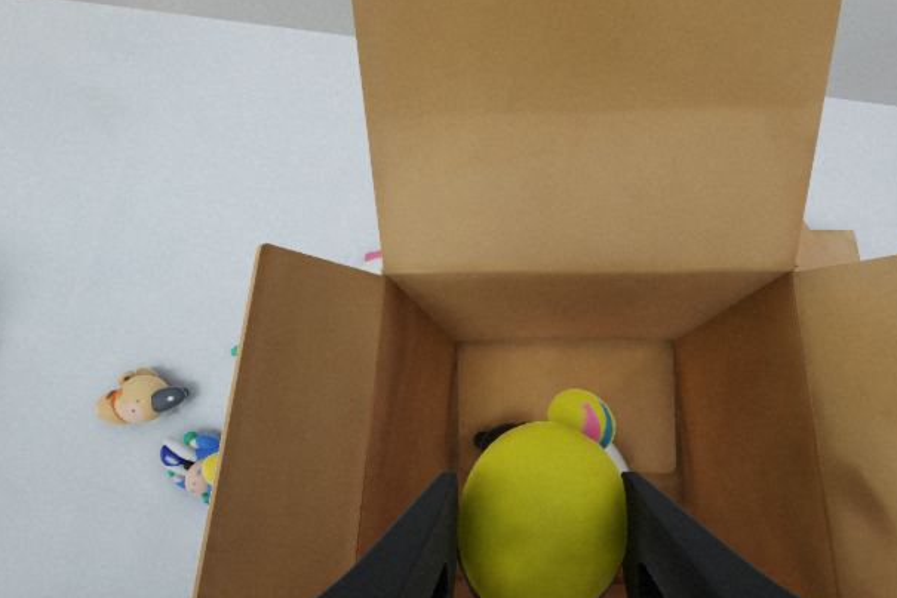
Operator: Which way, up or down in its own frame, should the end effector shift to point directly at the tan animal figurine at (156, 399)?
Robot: down
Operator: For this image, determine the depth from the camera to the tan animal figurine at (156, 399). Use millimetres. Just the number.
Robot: 309
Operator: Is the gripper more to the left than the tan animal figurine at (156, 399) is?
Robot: No.
